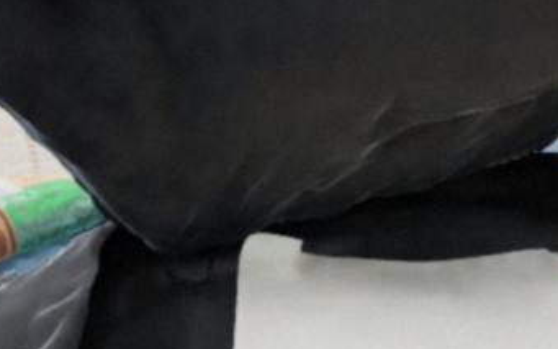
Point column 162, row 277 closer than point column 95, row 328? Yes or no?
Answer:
No.
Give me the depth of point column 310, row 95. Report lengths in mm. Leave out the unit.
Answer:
146
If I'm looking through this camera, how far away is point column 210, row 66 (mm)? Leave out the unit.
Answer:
129
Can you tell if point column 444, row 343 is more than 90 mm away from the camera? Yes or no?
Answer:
Yes.
